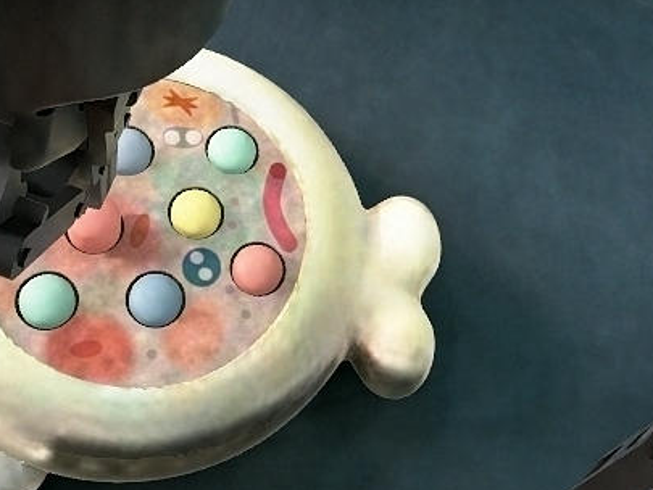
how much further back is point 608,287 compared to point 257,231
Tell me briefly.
The depth gap between point 257,231 and the farther point 608,287 is 9.0cm.
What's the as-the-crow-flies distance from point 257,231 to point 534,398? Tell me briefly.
Measured point to point, point 257,231 and point 534,398 are 16.5cm apart.
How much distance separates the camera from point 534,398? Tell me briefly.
Along the camera's viewing axis, point 534,398 is 41.9cm out.
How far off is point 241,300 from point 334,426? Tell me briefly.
As the crow flies, point 334,426 to point 241,300 is 8.3cm.
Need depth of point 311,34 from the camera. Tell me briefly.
The distance from the camera to point 311,34 is 45.8cm.
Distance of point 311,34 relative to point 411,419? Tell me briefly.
The vector from point 411,419 to point 311,34 has a length of 21.0cm.
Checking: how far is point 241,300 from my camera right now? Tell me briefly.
Along the camera's viewing axis, point 241,300 is 34.8cm out.
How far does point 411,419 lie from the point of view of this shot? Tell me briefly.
Seen from the camera, point 411,419 lies at a depth of 40.1cm.
